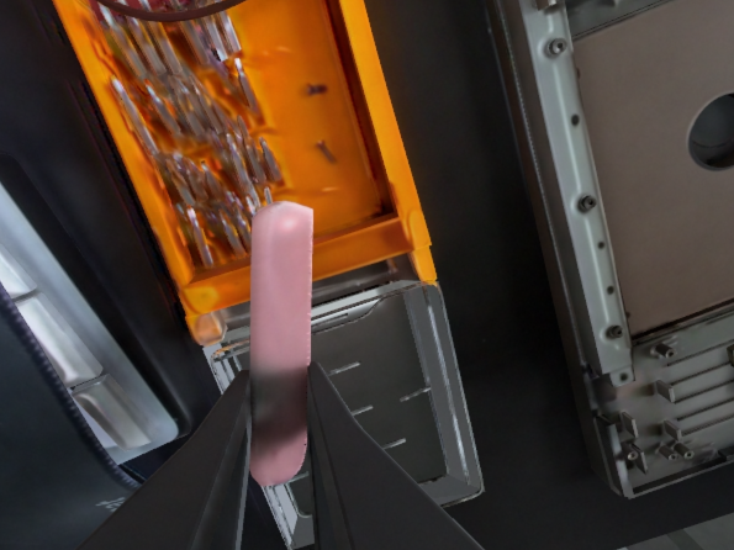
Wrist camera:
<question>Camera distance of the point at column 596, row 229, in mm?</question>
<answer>155</answer>
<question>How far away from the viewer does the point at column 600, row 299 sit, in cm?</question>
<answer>16.4</answer>
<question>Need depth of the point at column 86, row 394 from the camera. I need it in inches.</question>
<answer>5.0</answer>
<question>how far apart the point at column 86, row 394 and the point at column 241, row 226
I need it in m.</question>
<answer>0.084</answer>
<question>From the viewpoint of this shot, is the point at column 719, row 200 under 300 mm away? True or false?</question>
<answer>true</answer>
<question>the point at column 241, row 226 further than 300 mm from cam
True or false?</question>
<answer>false</answer>
